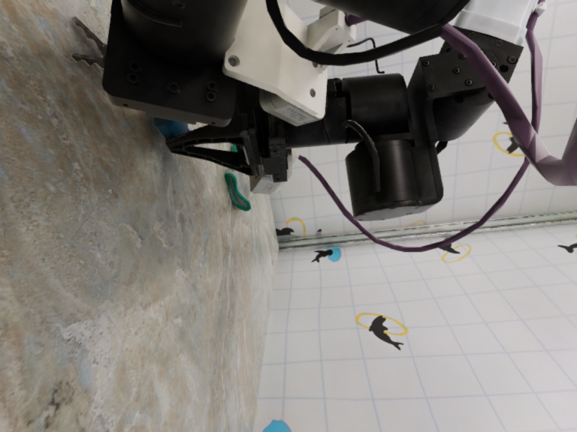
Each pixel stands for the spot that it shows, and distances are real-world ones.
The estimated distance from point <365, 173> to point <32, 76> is 21.5 cm.
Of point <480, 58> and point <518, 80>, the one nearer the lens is point <480, 58>.
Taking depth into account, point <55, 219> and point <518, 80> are 97.4 cm apart.
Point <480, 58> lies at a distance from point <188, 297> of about 28.6 cm.
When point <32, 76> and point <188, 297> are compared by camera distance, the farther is point <188, 297>.
